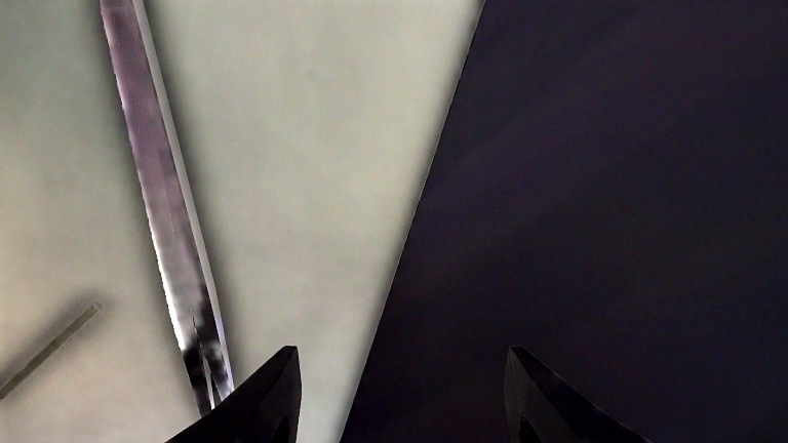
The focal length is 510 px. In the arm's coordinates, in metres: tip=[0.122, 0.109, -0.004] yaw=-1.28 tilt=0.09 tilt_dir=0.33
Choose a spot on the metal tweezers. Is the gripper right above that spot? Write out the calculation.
Metal tweezers: pixel (138, 50)
Where the gripper would land: (401, 278)
Offset right in the image ~ -0.067 m
Offset up in the image ~ 0.067 m
Image right, in the arm's axes = (cos(yaw), sin(yaw)) = (cos(-1.28), sin(-1.28)) = (0.287, -0.958)
Image up, in the arm's axes = (-sin(yaw), cos(yaw)) = (0.958, 0.287)
Move = offset right * image right + offset up * image up = -0.067 * (0.287, -0.958) + 0.067 * (0.958, 0.287) = (0.045, 0.083) m
Target = tip + move = (0.122, 0.109) + (0.045, 0.083) = (0.167, 0.192) m
Distance to move = sqrt(0.045**2 + 0.083**2) = 0.094 m
Lined up (within 0.02 m)? 0.094 >= 0.02, so no
